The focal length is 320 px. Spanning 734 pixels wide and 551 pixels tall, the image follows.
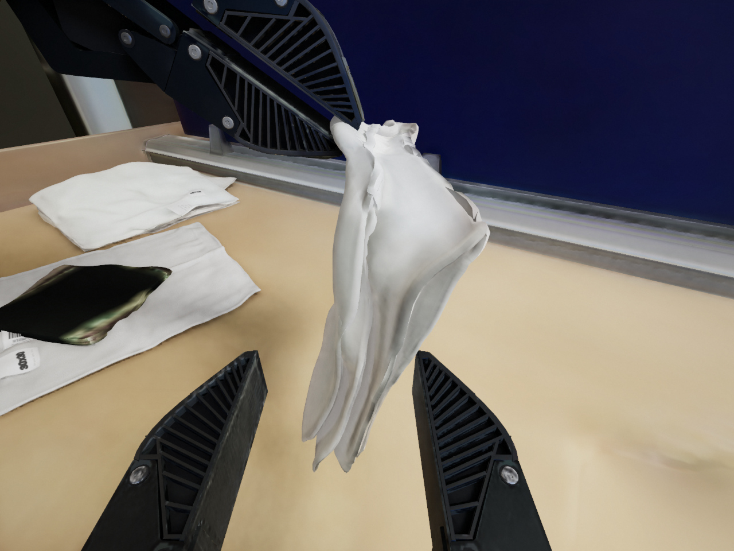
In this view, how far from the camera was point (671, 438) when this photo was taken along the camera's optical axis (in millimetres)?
282

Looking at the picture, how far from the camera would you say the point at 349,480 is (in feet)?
0.83

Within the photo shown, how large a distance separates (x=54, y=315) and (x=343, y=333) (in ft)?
1.50

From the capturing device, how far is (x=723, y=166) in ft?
1.32

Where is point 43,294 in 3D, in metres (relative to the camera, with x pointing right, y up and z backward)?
(-0.434, -0.025, -0.426)

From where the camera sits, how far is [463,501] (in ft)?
0.28

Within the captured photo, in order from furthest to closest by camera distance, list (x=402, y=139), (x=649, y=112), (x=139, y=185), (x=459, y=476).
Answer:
(x=139, y=185) → (x=649, y=112) → (x=402, y=139) → (x=459, y=476)

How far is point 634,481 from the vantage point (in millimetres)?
253

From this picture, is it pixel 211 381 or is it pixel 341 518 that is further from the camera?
pixel 341 518

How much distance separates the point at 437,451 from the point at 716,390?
1.346ft

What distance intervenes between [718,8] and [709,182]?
0.640ft

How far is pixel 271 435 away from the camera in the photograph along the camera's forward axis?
28.3 centimetres

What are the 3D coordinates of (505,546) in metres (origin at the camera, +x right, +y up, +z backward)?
(0.033, -0.064, -0.076)

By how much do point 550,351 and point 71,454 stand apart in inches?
18.70

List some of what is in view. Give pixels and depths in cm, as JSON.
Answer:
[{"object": "black towel", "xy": [54, 303], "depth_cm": 40.8}]

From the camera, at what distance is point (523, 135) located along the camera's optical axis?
1.622 ft

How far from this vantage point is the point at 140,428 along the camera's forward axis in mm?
288

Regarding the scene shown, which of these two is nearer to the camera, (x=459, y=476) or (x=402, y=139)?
(x=459, y=476)
